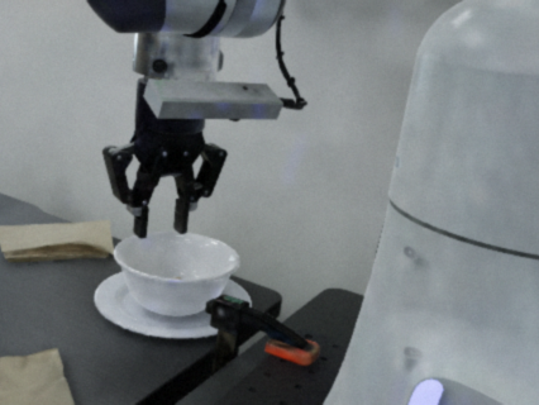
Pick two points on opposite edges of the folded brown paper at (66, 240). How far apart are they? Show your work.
Actual size ~ 14.9 cm
Edges: (0, 244), (112, 238)
Size in the image = sqrt((112 - 0)**2 + (244 - 238)**2) = 112 px
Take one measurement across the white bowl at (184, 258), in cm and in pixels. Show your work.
Actual size ~ 12.1 cm
Edges: (123, 274), (231, 274)
Size in the image = 231 - 123 = 108 px
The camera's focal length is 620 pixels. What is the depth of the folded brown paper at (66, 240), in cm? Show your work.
Depth = focal length * actual size / size in the image = 620 * 14.9 / 112 = 82.5 cm
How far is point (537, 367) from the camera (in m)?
0.243
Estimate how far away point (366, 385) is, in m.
0.289
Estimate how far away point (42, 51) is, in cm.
109.3
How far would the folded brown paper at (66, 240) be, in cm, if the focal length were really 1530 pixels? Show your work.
Depth = focal length * actual size / size in the image = 1530 * 14.9 / 112 = 203.5 cm
